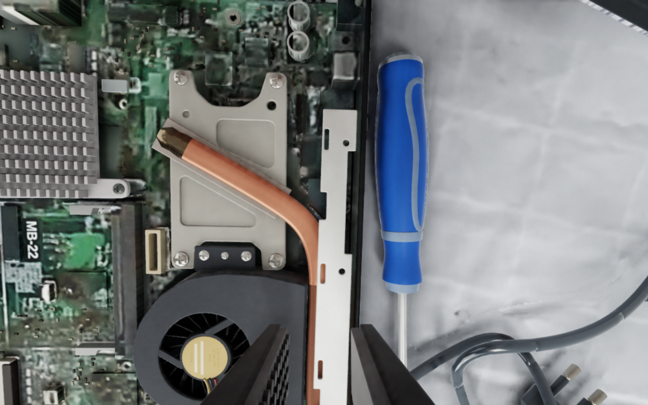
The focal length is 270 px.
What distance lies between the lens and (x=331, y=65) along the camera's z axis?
4.52 inches

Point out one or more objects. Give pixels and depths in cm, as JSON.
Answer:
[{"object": "black power cord", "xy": [472, 346], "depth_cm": 12.8}, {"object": "blue screwdriver", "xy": [410, 193], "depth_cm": 10.6}]

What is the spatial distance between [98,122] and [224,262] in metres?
0.08

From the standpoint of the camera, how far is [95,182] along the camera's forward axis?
10.7cm

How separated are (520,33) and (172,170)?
0.16m

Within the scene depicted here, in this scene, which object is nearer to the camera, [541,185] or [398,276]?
[398,276]

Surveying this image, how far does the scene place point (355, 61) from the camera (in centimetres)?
10.6

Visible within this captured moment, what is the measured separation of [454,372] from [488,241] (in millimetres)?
60

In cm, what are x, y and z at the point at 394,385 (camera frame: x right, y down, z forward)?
(1.3, 3.5, 5.3)

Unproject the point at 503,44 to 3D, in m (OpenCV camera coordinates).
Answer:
(0.082, -0.072, 0.125)

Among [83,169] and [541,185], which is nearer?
[83,169]

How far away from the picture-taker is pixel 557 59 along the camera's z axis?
126 millimetres

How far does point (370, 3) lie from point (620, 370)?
0.691 feet

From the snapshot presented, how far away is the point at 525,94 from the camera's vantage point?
127mm

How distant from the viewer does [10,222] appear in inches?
4.45

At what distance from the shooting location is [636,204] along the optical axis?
13.3 centimetres

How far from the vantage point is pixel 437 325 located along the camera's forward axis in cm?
13.4
